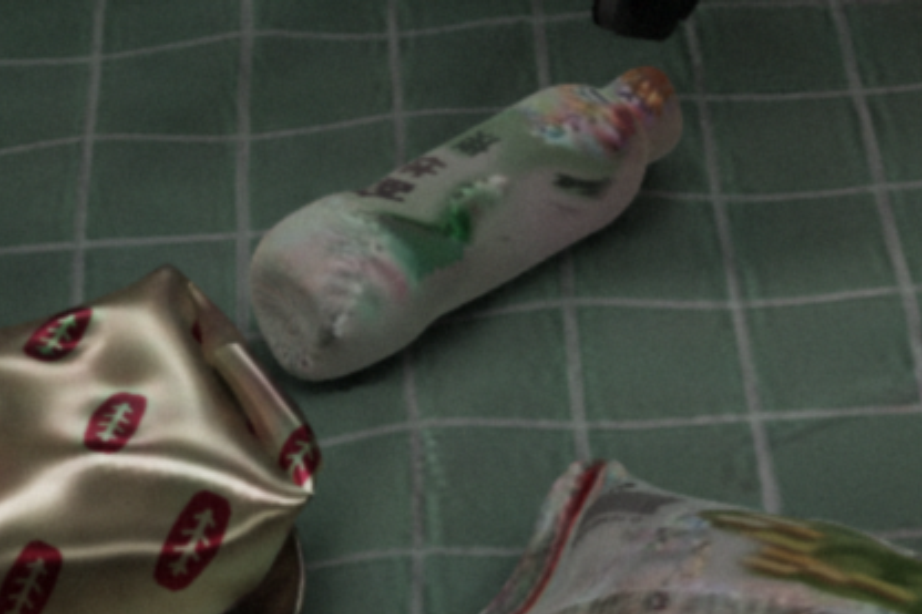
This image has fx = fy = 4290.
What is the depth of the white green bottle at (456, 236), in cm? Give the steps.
True span ≈ 3.4 cm
Opposite edges: (417, 157), (485, 292)
Span in the image = √((485 - 417)² + (292 - 157)²) = 151 px
Depth = focal length × true span / span in the image = 4290 × 3.4 / 151 = 96.6 cm
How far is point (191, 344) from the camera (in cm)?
88.6
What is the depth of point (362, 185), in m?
1.03
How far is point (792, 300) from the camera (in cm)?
98.1
